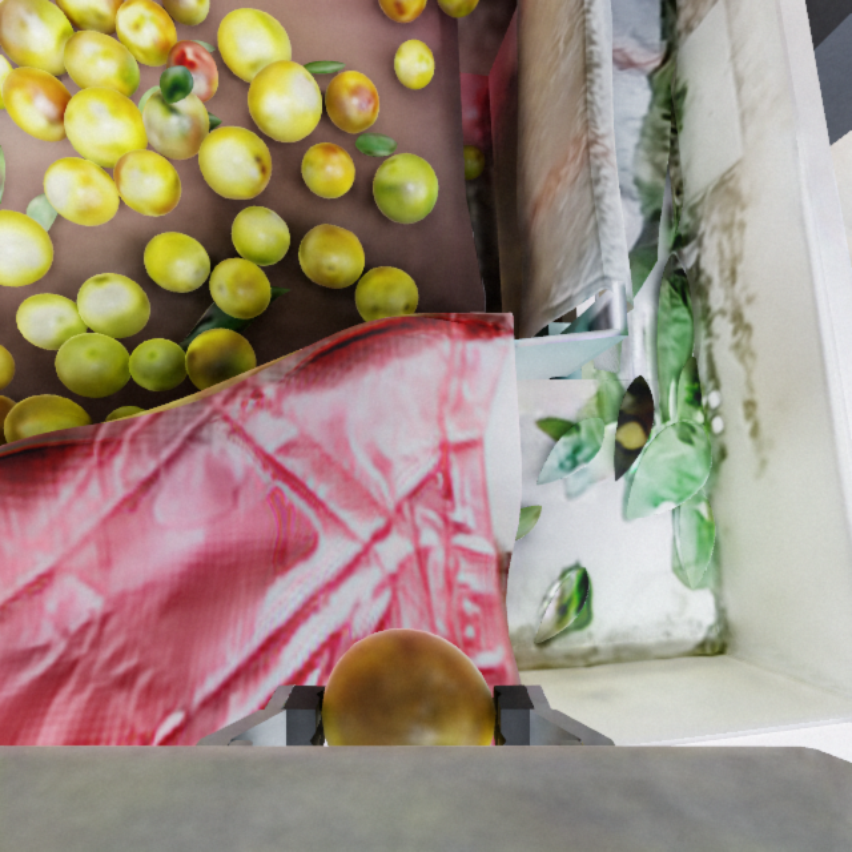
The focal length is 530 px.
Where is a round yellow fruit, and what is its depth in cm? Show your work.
Location: (244, 165)
Edge pixels: (198, 163), (271, 163)
Size in pixels = 271 - 198 = 73 px
True size ≈ 4.0 cm
Depth = focal length * true size / size in pixels = 530 * 4.0 / 73 = 29.0 cm
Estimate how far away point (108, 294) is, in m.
0.28
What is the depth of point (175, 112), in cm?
30.1
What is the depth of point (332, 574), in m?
0.22
